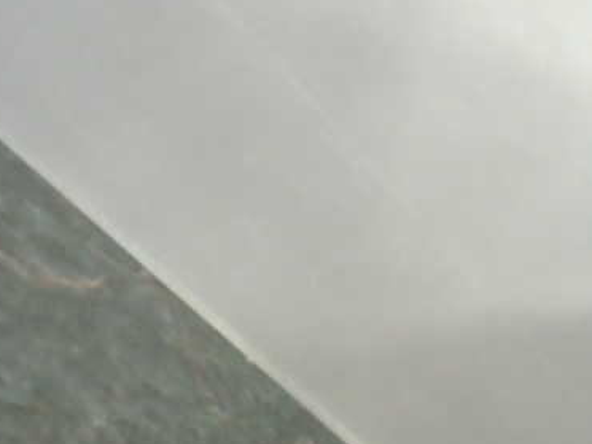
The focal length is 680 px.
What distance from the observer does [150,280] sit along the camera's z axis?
0.70 m

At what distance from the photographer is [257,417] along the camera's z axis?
69.6 cm

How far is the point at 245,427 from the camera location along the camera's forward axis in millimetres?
673

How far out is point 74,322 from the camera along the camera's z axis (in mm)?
587

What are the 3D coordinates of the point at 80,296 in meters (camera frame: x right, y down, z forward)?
(-0.175, 0.060, 0.611)

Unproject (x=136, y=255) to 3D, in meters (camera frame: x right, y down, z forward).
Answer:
(-0.154, 0.031, 0.715)

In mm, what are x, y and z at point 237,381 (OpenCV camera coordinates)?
(-53, 157, 709)

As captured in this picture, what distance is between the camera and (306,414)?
0.77 meters

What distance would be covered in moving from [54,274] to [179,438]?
16.9 centimetres

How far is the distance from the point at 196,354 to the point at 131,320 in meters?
0.08

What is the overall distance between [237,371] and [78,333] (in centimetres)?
18.7

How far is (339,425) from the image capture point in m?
0.82

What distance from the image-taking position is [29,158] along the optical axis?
68.0cm

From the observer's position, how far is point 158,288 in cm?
70.1

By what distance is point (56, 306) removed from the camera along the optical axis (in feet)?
1.91
